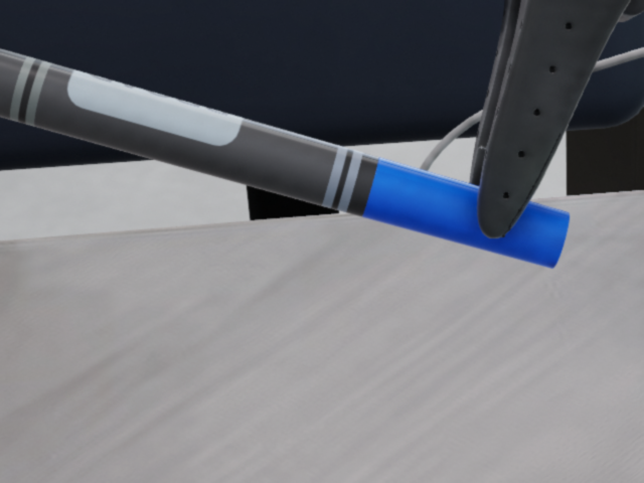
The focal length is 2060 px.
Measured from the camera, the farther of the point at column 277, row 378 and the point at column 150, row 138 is the point at column 277, row 378.
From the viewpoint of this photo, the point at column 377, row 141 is 1.28 meters away.
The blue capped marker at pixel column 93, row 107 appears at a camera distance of 0.46 meters.
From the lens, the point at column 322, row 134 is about 1.27 meters away.
